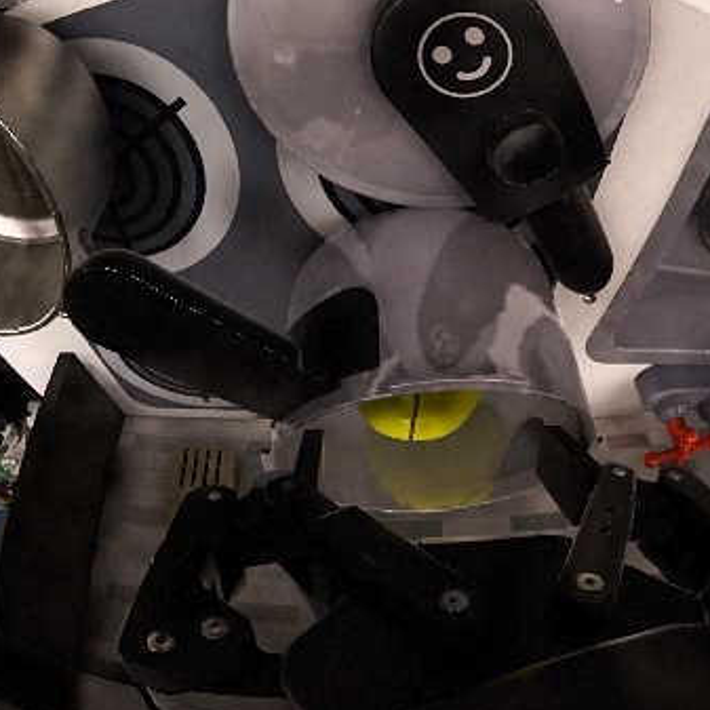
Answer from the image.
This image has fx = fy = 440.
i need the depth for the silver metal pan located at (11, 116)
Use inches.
3.0 inches

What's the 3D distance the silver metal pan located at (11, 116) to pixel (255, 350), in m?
0.091 metres

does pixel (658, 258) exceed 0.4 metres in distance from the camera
no

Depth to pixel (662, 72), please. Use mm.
105 millimetres

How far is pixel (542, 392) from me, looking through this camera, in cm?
11.2 centimetres

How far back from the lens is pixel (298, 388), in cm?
12.0 centimetres

